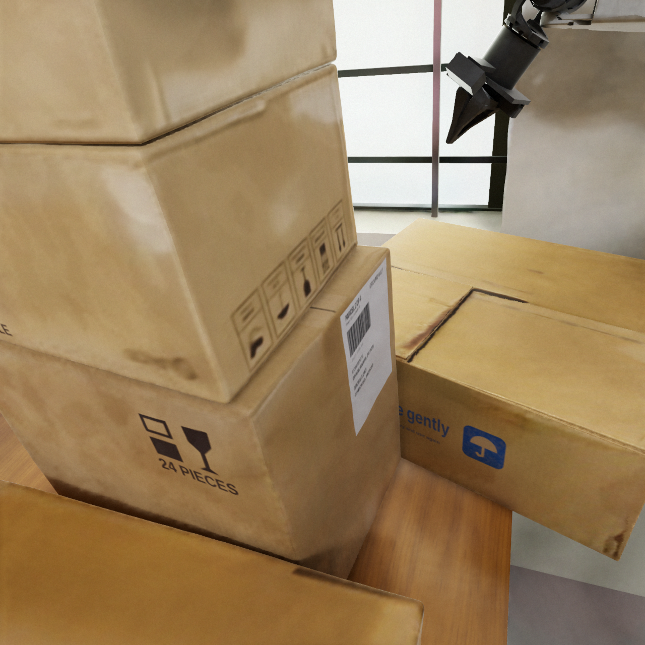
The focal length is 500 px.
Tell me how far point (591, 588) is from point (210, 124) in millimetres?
1577

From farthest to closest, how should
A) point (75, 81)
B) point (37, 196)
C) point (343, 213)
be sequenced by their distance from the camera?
1. point (343, 213)
2. point (37, 196)
3. point (75, 81)

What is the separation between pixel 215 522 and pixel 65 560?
0.132m

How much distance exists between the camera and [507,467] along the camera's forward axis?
0.564m

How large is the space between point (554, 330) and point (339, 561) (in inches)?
14.29

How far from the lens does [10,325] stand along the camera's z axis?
15.57 inches

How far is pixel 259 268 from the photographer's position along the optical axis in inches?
13.24

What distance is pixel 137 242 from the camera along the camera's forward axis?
274mm

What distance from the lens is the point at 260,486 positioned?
0.370 metres

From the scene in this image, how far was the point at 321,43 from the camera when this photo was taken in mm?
375

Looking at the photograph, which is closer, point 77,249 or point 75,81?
point 75,81

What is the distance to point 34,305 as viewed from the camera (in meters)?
0.360

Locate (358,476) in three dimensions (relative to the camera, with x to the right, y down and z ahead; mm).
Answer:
(38, 162, 523)

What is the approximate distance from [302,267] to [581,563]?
1.360 m

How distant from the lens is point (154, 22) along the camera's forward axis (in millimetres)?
233

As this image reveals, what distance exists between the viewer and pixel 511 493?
0.583 meters

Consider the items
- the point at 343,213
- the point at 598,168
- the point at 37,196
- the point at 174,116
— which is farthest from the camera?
the point at 598,168

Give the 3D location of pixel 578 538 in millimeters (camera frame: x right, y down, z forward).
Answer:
(285, 240, 554)

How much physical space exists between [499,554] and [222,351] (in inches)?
17.04

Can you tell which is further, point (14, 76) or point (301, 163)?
point (301, 163)

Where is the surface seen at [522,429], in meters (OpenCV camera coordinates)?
(0.210, 0.112, 0.521)

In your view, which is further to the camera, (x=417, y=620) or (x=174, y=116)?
(x=417, y=620)

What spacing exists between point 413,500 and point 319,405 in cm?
29.6
